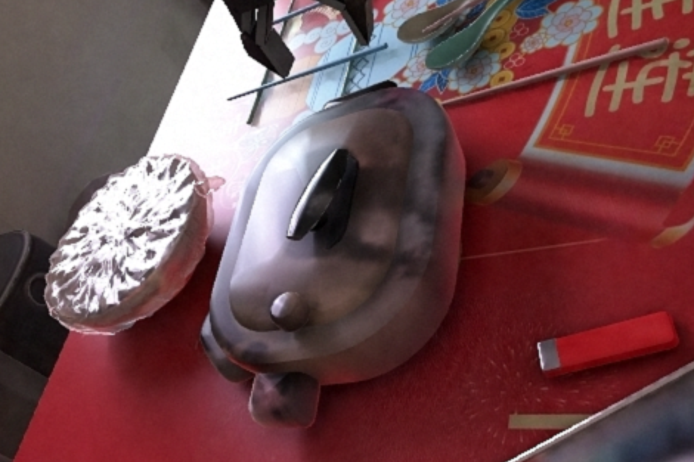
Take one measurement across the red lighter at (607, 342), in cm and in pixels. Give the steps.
Actual span ≈ 2.4 cm
Edges: (603, 326), (612, 363)
Span in pixels = sqrt((612 - 603)^2 + (363 - 326)^2) = 38 px
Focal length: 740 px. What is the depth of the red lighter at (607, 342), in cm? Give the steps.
Distance = focal length * actual span / span in pixels = 740 * 2.4 / 38 = 46.7 cm
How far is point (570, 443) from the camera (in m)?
0.439
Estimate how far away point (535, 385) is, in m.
0.486
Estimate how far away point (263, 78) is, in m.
0.907
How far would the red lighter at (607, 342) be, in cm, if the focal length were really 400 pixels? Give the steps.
Distance = focal length * actual span / span in pixels = 400 * 2.4 / 38 = 25.3 cm
